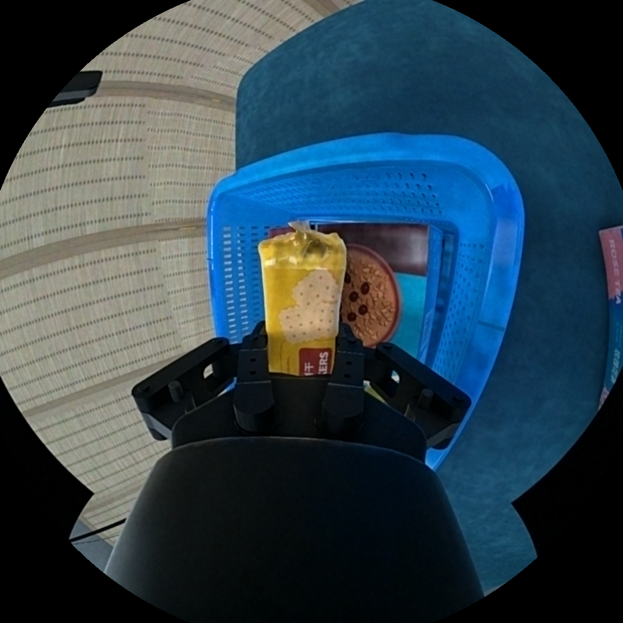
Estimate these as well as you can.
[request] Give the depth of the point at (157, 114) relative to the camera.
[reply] 429 mm
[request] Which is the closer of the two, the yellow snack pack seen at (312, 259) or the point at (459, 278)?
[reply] The yellow snack pack seen at (312, 259)
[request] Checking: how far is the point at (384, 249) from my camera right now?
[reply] 154 mm
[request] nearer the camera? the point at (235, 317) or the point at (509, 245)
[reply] The point at (509, 245)
